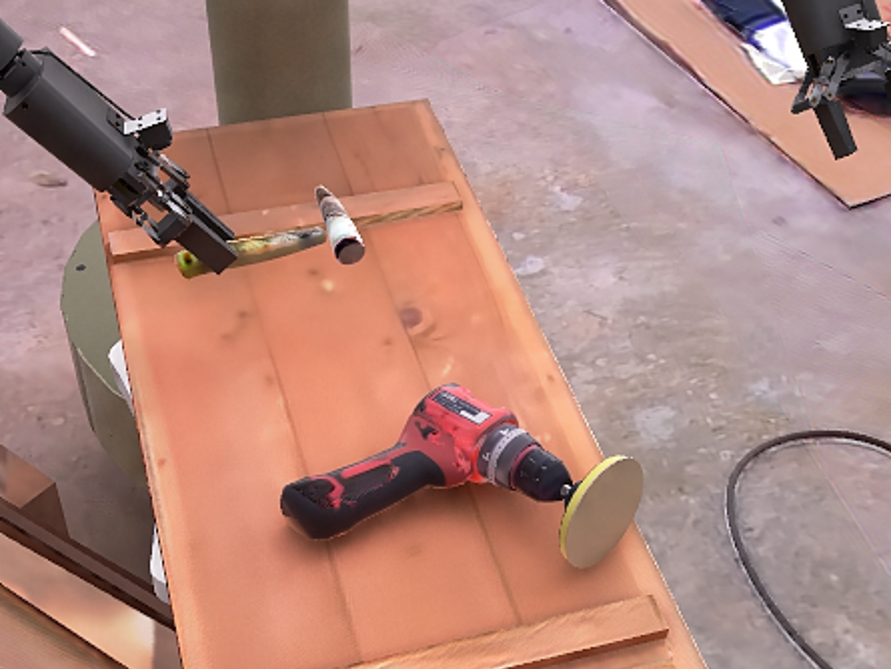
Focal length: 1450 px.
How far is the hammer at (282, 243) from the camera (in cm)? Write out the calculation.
Physical span: about 7.7 cm
Opposite edges: (236, 253), (326, 235)
Span in pixels = sqrt((326 - 236)^2 + (253 - 235)^2) = 92 px
Distance from the camera = focal length * physical span / span in pixels = 1450 * 7.7 / 92 = 121.4 cm
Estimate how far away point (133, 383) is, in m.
1.269
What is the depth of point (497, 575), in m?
1.137
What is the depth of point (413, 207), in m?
1.452
